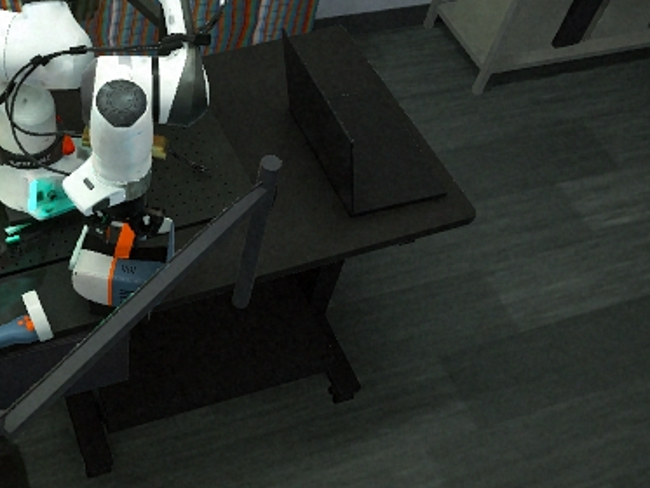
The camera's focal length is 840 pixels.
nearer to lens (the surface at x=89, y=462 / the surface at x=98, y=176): surface at x=98, y=176
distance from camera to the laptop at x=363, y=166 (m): 1.87
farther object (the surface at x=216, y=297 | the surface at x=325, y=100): surface at x=216, y=297
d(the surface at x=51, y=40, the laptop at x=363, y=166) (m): 0.77
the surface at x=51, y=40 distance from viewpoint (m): 1.31
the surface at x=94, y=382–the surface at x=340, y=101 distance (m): 0.85
